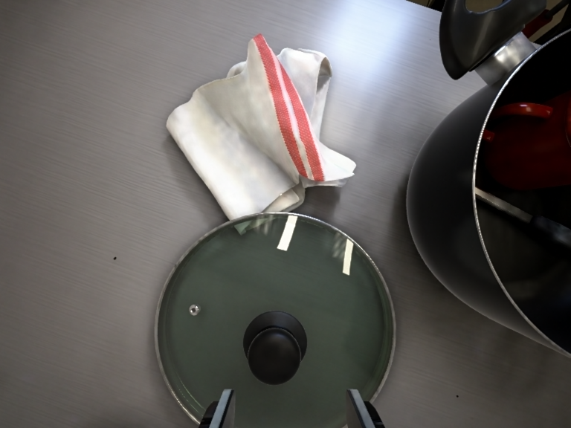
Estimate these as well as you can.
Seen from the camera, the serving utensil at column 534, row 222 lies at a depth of 8.9 in.
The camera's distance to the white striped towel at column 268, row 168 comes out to 9.3 in.
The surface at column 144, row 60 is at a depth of 10.0 in.
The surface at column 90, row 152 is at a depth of 9.8 in.
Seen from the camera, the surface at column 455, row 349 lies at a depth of 9.4 in.
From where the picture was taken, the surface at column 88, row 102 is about 9.9 in away.
